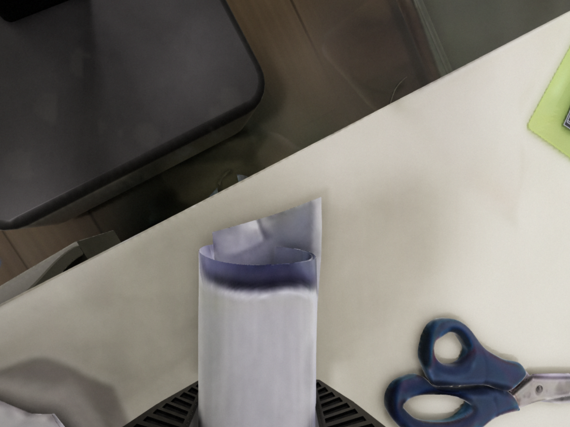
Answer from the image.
Find the distance between the point at (393, 420) and the short white paper roll at (248, 324). Give it in centimeters. Format: JSON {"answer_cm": 16.0}
When you look at this picture and think about how far things are from the camera, which would you say is nearer, the point at (63, 233) or the blue handled scissors at (478, 377)? Format: JSON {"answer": "blue handled scissors at (478, 377)"}
please estimate depth for the point at (54, 144)
Give it in centimeters. Format: JSON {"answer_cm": 61.0}
How much distance lies between the point at (63, 233) and the blue handled scissors at (478, 377), point to point? Give it in centimeters. Format: JSON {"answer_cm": 94.9}
Need depth of the point at (308, 29) from the camera. Give it in centimeters. Format: JSON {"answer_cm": 105.2}
Which of the short white paper roll at (248, 324) and the point at (204, 11) is at the front, depth-wise? Format: JSON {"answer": "short white paper roll at (248, 324)"}
